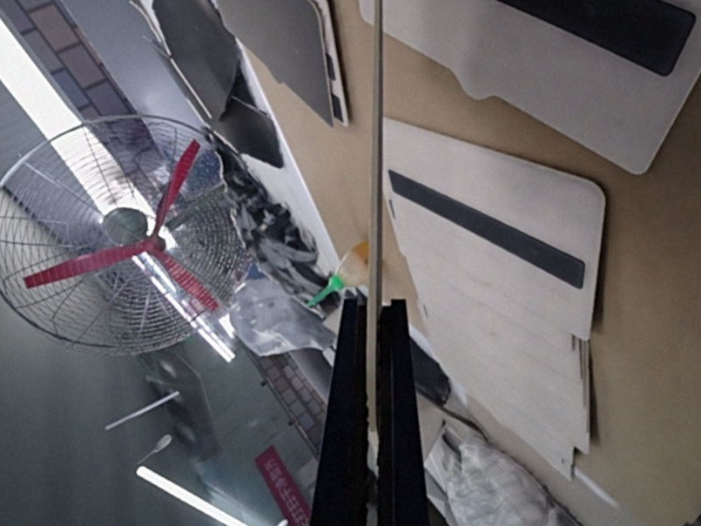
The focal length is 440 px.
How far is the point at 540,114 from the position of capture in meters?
0.289

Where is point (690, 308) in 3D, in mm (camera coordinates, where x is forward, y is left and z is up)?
(281, -232, -31)

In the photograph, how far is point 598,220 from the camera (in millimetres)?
296

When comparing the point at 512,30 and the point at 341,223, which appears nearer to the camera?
the point at 512,30

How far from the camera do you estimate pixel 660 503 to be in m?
0.465

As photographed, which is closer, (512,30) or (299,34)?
(512,30)

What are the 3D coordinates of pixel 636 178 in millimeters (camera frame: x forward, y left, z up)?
(259, -178, 53)

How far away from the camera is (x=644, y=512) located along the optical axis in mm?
508

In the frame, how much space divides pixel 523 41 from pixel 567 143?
73 mm

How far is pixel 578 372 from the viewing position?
419mm

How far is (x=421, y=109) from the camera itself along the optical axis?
1.331 ft

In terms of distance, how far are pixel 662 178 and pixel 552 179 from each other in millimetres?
77

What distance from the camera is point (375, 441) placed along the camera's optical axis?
130 mm

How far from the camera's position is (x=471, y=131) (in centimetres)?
36.5

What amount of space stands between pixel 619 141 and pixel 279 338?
141.4 cm

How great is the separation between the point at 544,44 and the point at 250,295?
54.80 inches

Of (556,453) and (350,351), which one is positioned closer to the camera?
(350,351)
